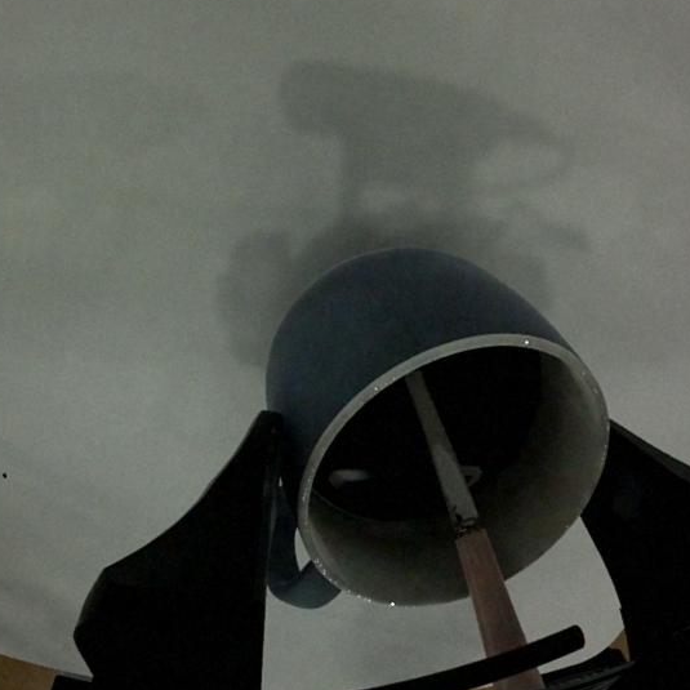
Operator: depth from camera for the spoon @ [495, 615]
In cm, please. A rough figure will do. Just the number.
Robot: 10
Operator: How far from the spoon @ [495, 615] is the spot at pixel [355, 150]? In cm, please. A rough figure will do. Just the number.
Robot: 17
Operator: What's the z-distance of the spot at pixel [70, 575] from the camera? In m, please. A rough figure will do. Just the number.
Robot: 0.24
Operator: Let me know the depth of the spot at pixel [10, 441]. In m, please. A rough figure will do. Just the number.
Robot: 0.20
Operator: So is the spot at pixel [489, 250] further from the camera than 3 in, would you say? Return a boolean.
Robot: True
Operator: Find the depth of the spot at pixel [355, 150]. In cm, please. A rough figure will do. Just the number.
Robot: 17
